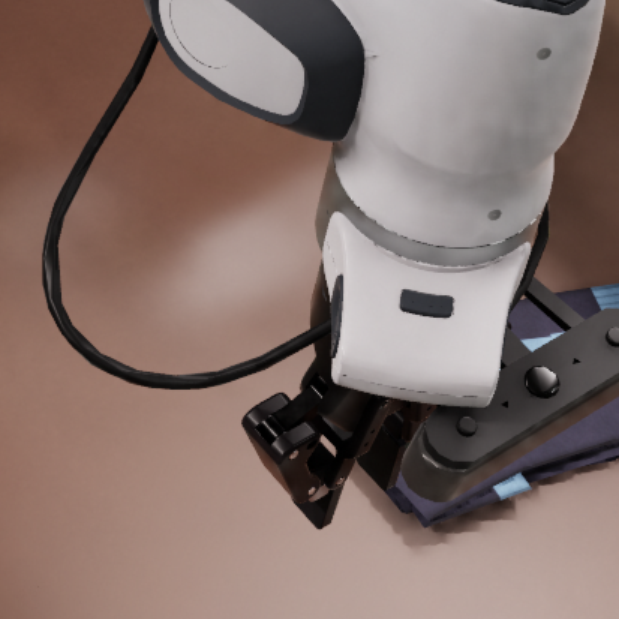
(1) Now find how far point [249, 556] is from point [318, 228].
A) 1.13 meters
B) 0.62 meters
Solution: B
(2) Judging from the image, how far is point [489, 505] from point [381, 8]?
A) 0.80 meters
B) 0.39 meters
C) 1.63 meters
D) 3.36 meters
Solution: A
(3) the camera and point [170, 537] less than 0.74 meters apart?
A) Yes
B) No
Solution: B
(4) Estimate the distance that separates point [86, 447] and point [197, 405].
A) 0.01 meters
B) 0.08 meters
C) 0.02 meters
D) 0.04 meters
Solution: B
